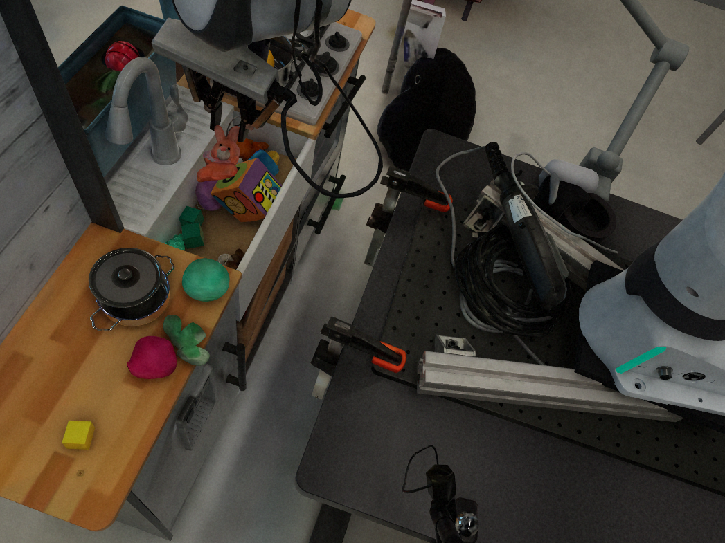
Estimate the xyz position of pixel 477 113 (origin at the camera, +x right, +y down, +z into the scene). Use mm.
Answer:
(413, -570, 2045)

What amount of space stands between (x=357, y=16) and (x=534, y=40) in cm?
132.7

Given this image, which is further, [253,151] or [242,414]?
[242,414]

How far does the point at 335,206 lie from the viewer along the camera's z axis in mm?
1721

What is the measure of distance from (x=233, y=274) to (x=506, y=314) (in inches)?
16.64

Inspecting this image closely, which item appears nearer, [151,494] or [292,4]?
[292,4]

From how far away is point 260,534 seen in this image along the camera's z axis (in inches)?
48.59

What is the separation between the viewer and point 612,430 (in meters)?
0.702

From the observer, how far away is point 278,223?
1.036 m

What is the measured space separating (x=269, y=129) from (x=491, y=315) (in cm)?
59.2

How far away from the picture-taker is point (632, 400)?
68.3cm

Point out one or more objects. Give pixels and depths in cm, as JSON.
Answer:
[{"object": "small pink plush rabbit", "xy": [227, 152], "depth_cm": 78.6}, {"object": "green plush toy", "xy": [215, 281], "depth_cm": 82.2}, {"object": "pink plush toy", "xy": [146, 353], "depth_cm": 76.0}, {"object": "faucet", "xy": [117, 119], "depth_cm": 80.0}, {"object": "small lid", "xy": [133, 265], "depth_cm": 83.4}]

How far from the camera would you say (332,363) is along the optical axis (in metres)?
0.746

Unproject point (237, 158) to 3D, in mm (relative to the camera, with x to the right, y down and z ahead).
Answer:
(-173, -157, 792)

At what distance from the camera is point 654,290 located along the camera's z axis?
1.973 ft

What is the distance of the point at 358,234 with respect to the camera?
5.522 feet

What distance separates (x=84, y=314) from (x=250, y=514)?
0.655m
